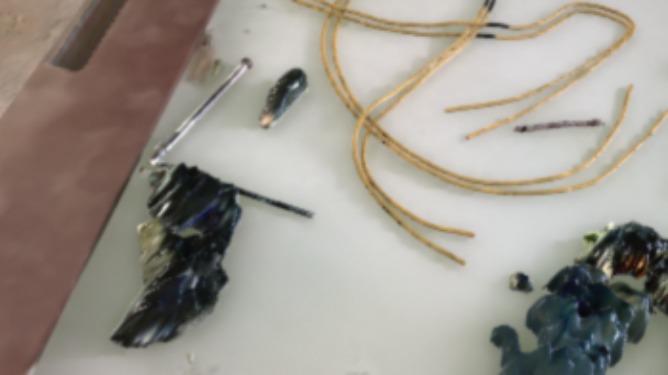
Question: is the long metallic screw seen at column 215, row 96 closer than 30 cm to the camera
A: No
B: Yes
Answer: A: No

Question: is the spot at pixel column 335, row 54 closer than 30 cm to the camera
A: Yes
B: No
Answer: B: No

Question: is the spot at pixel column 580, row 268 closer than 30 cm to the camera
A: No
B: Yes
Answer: A: No

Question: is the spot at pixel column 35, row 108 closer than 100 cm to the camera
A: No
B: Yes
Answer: B: Yes

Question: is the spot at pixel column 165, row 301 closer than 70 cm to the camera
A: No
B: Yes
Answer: B: Yes

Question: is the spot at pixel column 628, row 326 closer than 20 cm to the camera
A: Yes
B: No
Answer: B: No

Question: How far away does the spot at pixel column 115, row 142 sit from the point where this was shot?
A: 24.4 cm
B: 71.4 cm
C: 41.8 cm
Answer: C: 41.8 cm

